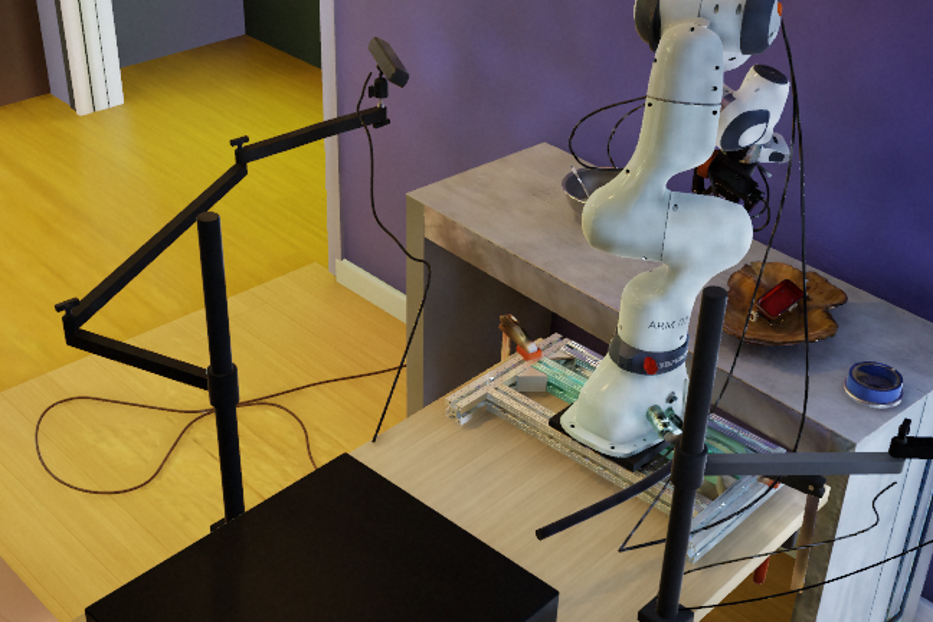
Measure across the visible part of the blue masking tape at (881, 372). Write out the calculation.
Actual size ≈ 9.1 cm
Edge pixels: (848, 375), (901, 388)
Apparent size = √((901 − 848)² + (388 − 375)²) = 55 px
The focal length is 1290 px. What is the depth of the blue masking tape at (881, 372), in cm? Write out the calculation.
Distance from the camera = focal length × actual size ÷ apparent size = 1290 × 9.1 ÷ 55 = 213.4 cm
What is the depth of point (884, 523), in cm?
244.0
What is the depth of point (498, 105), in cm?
326.3
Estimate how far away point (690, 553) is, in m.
1.896
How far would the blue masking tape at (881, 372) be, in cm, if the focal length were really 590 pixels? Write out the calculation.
Distance from the camera = focal length × actual size ÷ apparent size = 590 × 9.1 ÷ 55 = 97.6 cm
